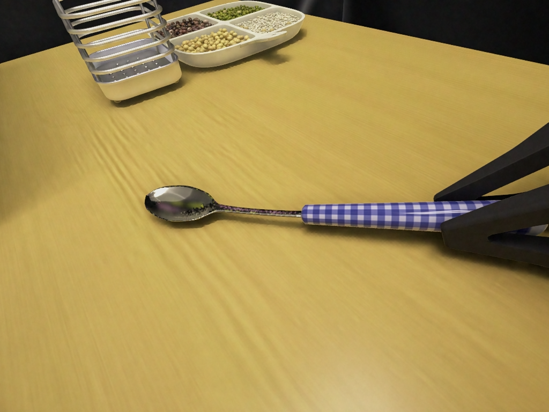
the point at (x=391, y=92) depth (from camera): 235 millimeters
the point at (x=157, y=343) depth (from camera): 117 millimeters
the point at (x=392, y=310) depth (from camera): 117 millimeters
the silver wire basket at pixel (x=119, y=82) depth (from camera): 247 millimeters
